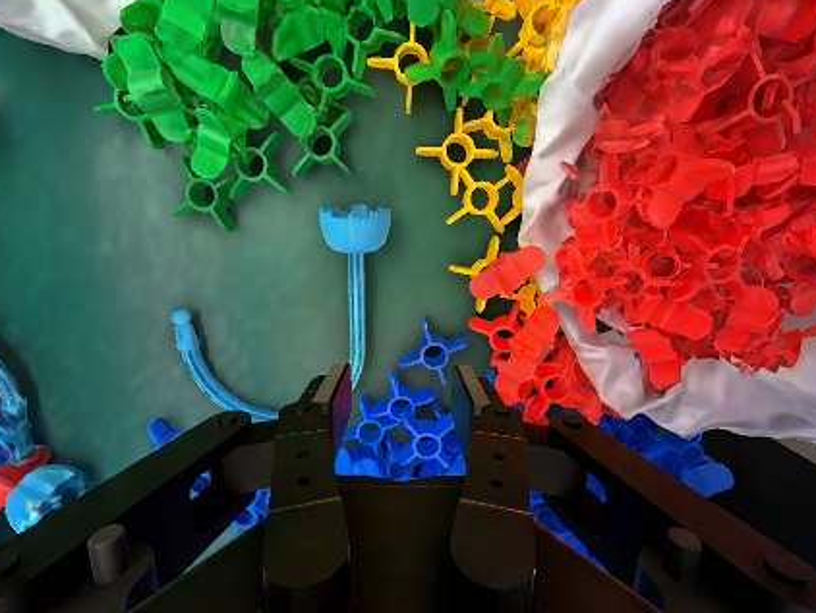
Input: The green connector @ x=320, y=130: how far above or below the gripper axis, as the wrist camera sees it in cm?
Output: 12.8cm up in the tool frame.
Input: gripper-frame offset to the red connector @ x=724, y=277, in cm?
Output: It's 18.3cm right, 3.7cm up and 6.8cm forward in the gripper's frame.
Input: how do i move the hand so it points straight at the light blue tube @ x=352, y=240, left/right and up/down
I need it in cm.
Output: 3.1cm left and 5.6cm up, then it's aligned.
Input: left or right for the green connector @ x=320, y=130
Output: Left for the green connector @ x=320, y=130.
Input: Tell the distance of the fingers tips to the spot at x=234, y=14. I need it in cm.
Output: 21.8cm.
